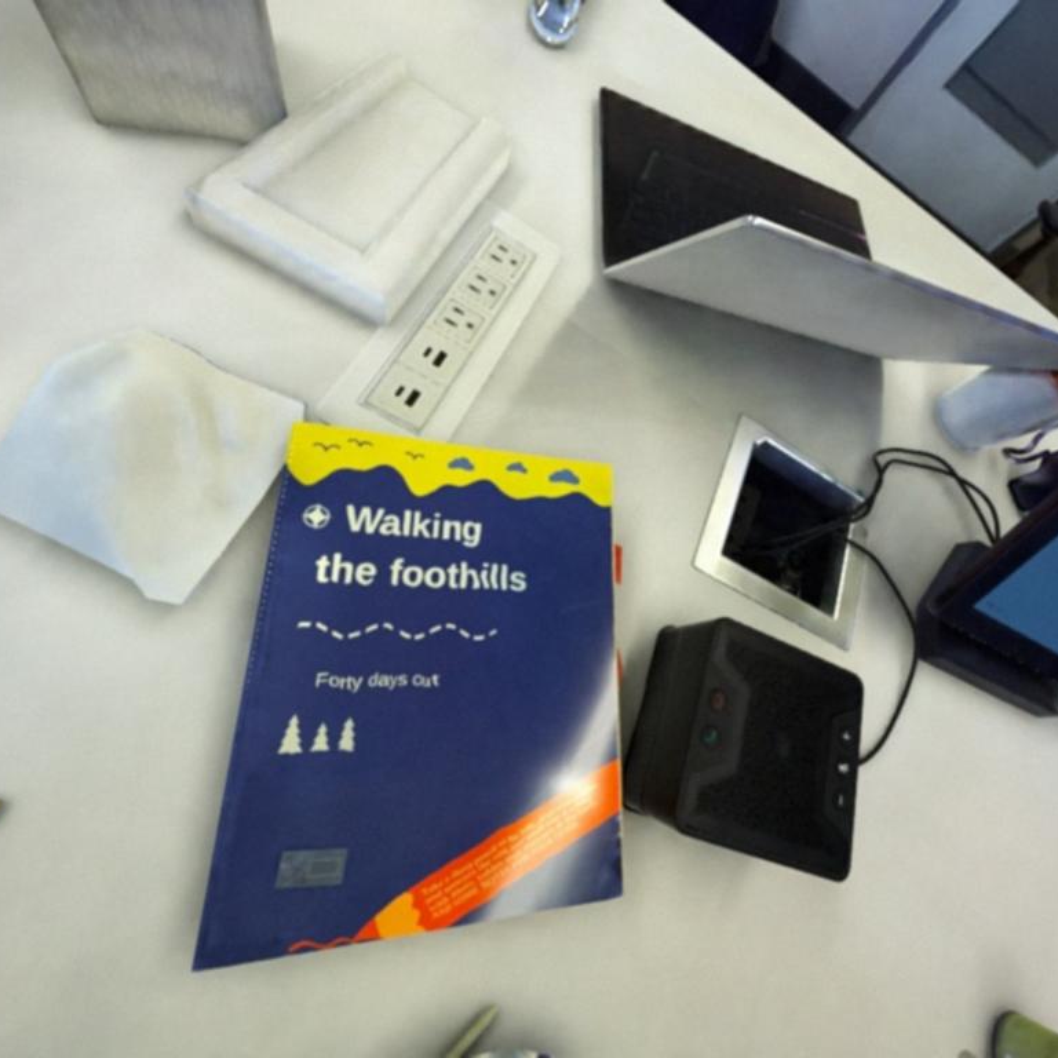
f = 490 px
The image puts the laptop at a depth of 28.5 centimetres.
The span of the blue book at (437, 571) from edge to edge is 18.5 centimetres.
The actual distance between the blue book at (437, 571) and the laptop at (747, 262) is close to 25.1 centimetres.
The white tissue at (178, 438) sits 24.7 centimetres from the camera.
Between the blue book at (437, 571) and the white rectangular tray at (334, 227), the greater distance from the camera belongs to the white rectangular tray.
